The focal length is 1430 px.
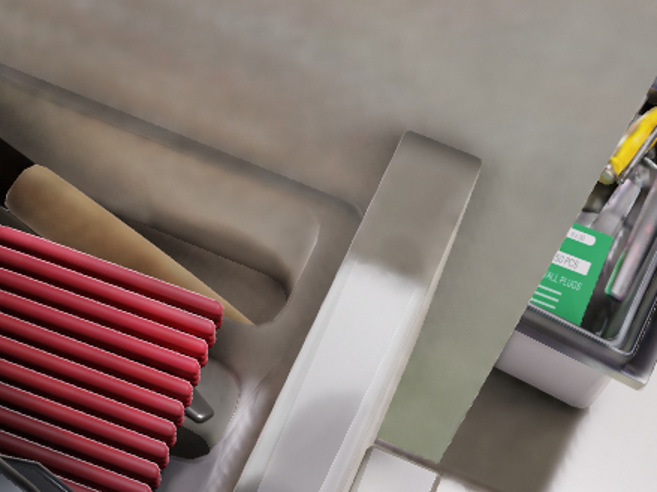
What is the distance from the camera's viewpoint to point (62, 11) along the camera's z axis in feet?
0.856

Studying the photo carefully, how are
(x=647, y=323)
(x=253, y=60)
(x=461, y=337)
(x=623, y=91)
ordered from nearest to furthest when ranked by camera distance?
(x=623, y=91), (x=253, y=60), (x=461, y=337), (x=647, y=323)

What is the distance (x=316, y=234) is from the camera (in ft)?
0.894

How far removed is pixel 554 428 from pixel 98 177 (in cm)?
67.8

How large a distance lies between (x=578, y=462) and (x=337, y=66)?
70.9 cm

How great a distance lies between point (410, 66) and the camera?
0.783 feet

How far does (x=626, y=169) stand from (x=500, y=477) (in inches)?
8.33

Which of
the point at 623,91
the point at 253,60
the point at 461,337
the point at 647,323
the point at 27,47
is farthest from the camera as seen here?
the point at 647,323

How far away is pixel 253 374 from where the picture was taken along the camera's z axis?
0.824 ft

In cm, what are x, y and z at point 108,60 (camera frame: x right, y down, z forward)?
(-4.1, -3.5, 26.7)

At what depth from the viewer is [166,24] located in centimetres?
25.3

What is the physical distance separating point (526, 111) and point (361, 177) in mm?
41

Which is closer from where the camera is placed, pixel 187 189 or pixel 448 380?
pixel 187 189

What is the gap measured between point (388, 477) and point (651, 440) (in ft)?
2.350

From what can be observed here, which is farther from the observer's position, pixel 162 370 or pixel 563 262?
pixel 563 262

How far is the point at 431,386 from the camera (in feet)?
1.024

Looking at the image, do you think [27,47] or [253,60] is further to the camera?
[27,47]

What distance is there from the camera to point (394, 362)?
225 millimetres

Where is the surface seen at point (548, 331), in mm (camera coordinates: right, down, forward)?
(126, 49, 817)

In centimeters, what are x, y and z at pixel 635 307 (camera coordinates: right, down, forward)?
(18.1, 3.6, 83.9)

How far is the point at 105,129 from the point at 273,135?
3.5cm

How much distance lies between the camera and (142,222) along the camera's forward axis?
0.295 m

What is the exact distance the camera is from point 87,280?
0.240 m
